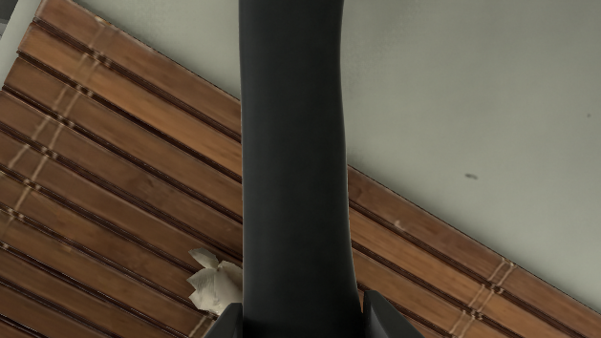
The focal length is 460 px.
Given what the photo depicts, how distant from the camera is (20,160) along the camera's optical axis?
15.0 cm

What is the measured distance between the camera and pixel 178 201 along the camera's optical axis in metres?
0.155

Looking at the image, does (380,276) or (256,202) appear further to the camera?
(380,276)

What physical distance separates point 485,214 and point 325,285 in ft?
0.305

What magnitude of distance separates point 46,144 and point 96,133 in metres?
0.017

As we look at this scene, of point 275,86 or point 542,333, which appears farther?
point 542,333

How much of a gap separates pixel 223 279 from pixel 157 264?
0.079 ft

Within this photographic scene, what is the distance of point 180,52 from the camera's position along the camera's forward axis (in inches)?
5.84

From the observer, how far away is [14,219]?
0.154m

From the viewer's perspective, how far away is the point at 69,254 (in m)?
0.157

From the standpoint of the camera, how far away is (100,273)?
158 mm

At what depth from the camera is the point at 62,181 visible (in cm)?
15.2

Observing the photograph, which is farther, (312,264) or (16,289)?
(16,289)

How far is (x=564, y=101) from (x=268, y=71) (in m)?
0.121

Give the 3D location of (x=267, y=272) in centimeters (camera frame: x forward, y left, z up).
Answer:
(9.3, 0.7, -2.1)

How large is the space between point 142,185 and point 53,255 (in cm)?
4.0

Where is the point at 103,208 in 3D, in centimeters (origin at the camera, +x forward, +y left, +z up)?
(15.4, 6.6, -1.3)

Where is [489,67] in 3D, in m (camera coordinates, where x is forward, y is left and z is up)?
(0.153, -0.064, 0.034)

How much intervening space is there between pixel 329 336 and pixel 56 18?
0.124 meters

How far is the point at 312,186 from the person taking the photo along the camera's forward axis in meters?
0.088

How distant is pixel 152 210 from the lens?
155 millimetres
